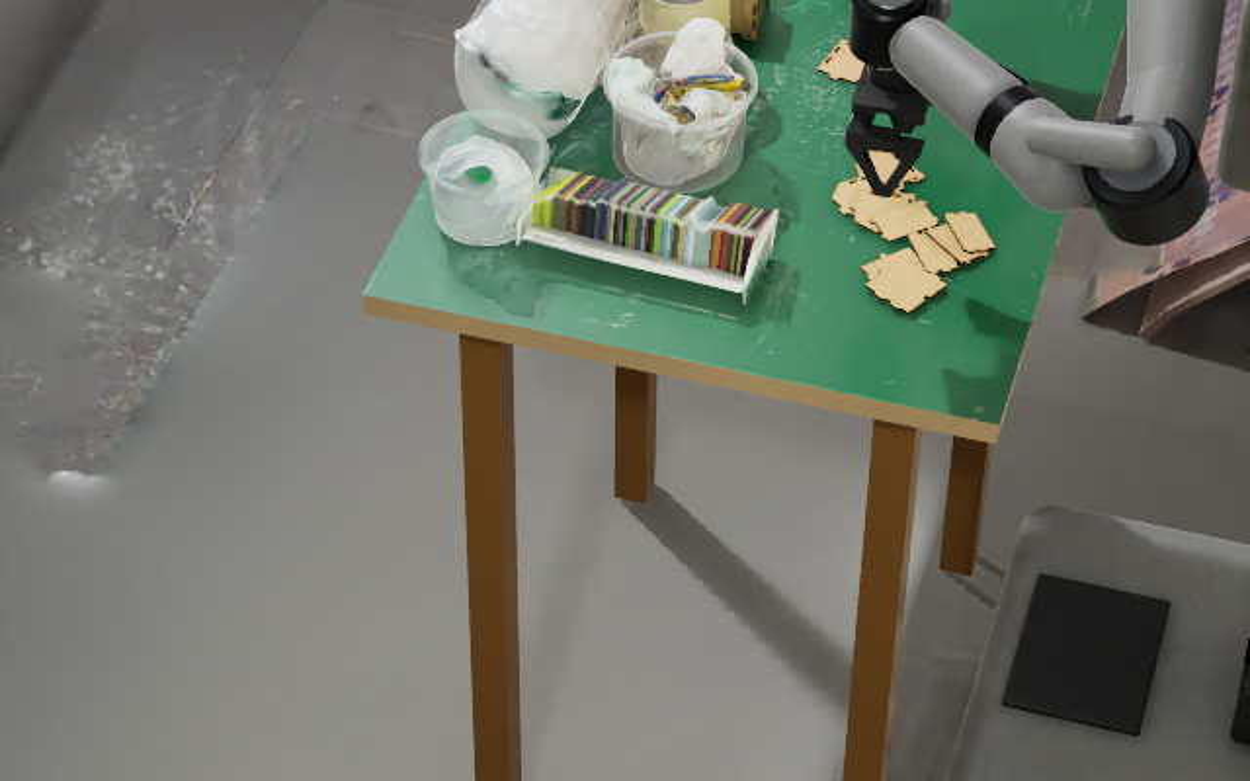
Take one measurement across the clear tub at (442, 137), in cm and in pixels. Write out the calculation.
True span: about 13.1 cm
Edge pixels: (483, 109), (483, 245)
Apparent span = 245 - 109 = 136 px
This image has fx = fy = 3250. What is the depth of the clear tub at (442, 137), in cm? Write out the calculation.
Distance = focal length * true span / apparent span = 3250 * 13.1 / 136 = 313.1 cm
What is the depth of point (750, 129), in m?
3.127
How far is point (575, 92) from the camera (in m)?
3.025
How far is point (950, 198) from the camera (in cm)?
305.6
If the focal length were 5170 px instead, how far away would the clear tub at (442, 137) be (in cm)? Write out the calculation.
Distance = focal length * true span / apparent span = 5170 * 13.1 / 136 = 498.0 cm
